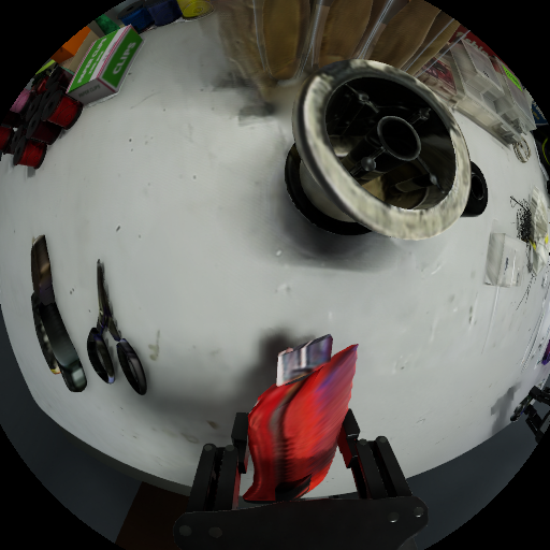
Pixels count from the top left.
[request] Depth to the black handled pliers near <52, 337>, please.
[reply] Depth: 12.5 centimetres.
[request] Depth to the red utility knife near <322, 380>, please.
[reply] Depth: 7.3 centimetres.
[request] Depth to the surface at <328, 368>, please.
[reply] Depth: 7.6 centimetres.
